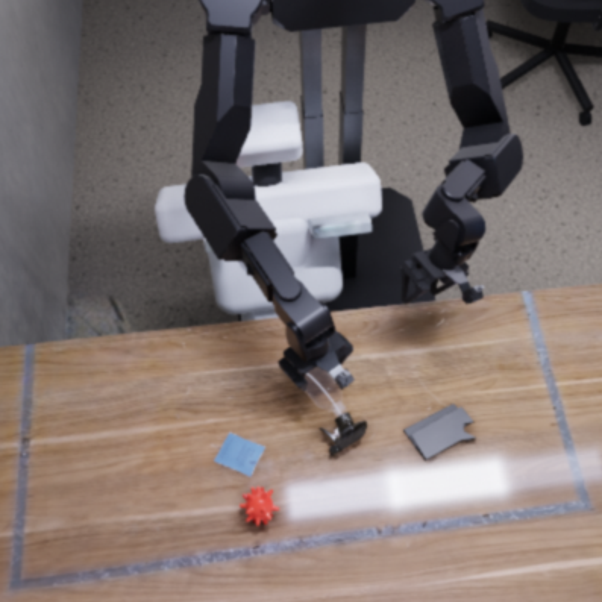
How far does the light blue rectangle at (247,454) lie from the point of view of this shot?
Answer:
1.45 m
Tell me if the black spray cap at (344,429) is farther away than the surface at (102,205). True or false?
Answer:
false
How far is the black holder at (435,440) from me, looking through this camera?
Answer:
1.44 m
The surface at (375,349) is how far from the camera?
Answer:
1.56 m
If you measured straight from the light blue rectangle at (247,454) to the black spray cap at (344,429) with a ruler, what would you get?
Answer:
0.19 m
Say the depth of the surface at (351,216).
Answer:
1.78 m
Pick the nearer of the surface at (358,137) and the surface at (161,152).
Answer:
the surface at (358,137)
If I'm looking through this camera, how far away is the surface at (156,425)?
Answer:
1.49 m
